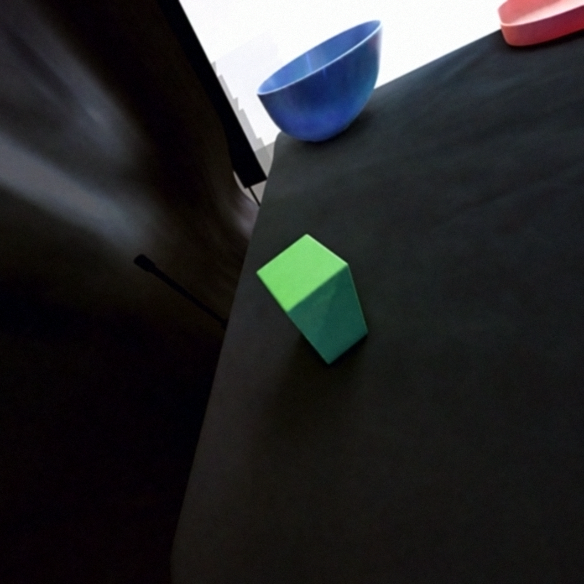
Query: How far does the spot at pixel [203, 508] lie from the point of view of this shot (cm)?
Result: about 10.6 centimeters
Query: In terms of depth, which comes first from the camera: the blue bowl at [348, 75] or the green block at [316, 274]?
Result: the green block
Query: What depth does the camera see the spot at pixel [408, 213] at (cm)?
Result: about 16.2 centimeters
